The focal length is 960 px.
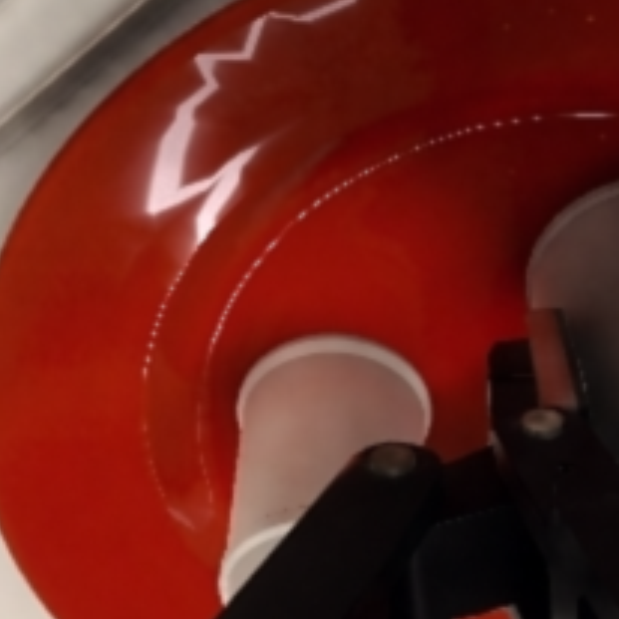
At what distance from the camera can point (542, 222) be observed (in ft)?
0.65

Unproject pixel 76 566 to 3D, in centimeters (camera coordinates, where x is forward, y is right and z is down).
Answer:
(24.6, -5.3, 5.9)

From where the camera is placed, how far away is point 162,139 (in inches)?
6.87

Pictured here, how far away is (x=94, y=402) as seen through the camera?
221 mm

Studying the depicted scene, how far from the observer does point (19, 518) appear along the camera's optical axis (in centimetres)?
23.3

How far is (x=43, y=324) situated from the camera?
0.20m

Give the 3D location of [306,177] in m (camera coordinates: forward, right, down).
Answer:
(0.192, 0.000, -0.027)

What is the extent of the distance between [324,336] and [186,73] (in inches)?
3.04

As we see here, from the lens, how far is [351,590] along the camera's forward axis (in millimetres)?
98

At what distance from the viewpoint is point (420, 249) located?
20.5 centimetres

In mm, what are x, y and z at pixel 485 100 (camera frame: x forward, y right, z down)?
(178, 34, -40)

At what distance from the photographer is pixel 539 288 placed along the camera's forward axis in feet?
0.58

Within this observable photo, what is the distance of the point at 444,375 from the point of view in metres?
0.23
